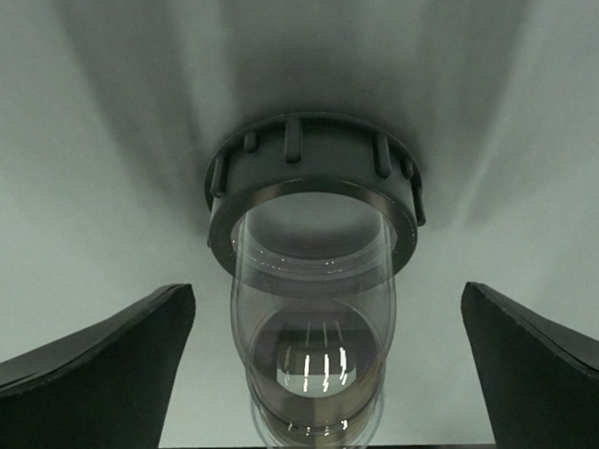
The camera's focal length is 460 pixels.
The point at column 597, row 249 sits 167 mm from the camera.
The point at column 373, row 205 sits 119 mm from the camera.
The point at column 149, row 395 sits 122 mm from the camera.
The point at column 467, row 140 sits 129 mm from the camera.
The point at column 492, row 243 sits 166 mm from the camera.
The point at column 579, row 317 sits 206 mm from the camera.
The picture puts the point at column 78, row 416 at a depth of 90 mm.
